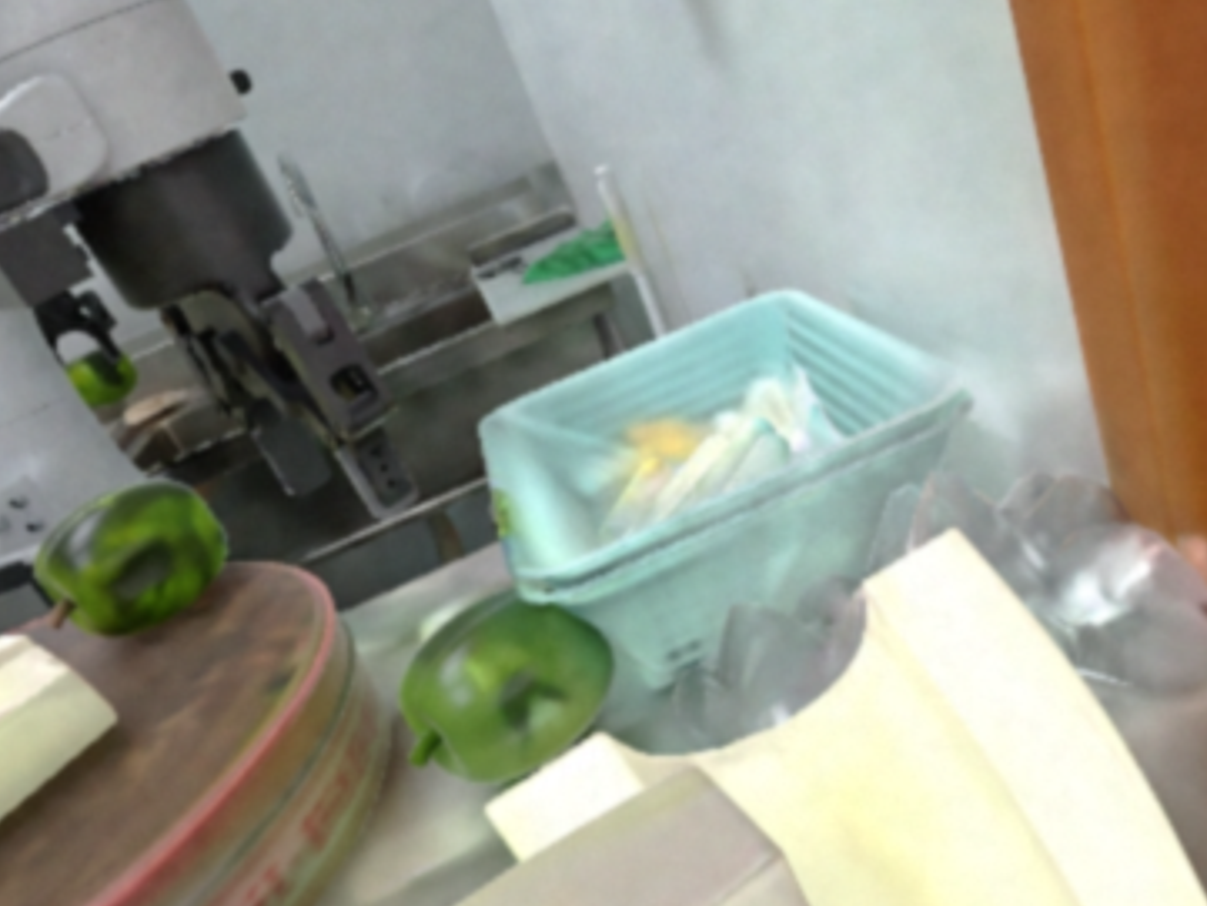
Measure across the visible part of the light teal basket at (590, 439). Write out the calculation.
Physical span ≈ 24.5 cm
Edge pixels: (495, 515), (896, 337)
Apparent span = √((896 - 495)² + (515 - 337)²) = 439 px
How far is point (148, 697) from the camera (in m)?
0.591
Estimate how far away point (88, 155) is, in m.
0.395
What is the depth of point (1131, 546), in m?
0.456
